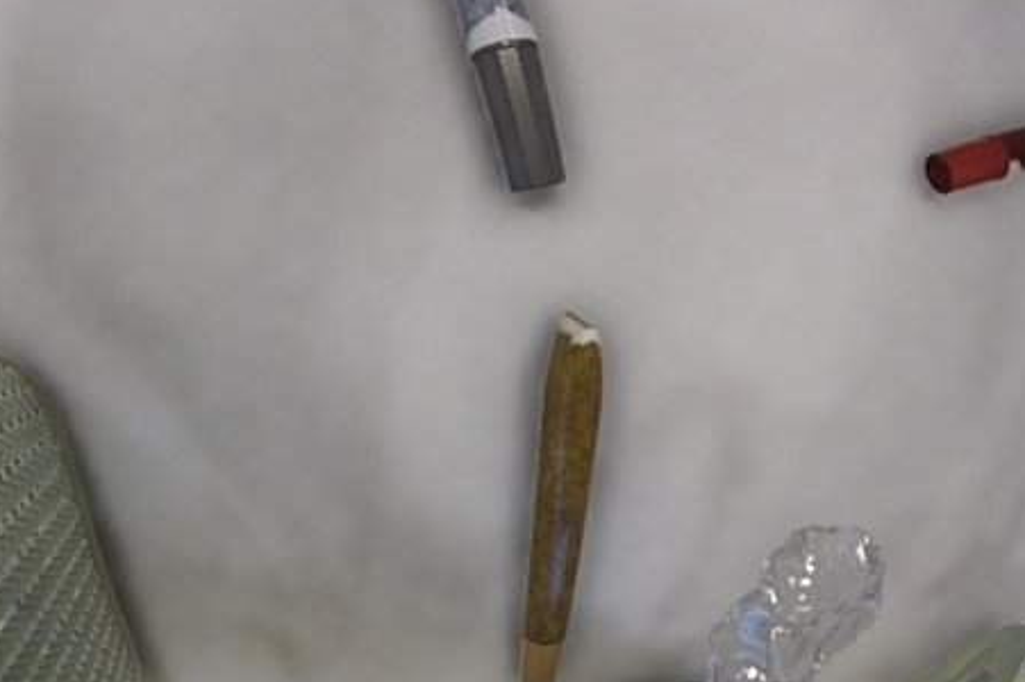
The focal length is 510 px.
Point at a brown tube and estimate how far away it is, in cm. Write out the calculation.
Pixel: (548, 578)
Edge pixels: (536, 476), (590, 482)
Span in pixels = sqrt((590 - 536)^2 + (482 - 476)^2) = 54 px
Actual span: about 1.3 cm
Distance = focal length * actual span / span in pixels = 510 * 1.3 / 54 = 12.3 cm
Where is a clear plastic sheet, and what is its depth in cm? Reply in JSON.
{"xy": [801, 576], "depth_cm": 13.3}
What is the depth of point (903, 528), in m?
0.150
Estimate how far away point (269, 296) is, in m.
0.116
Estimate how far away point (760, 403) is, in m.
0.128
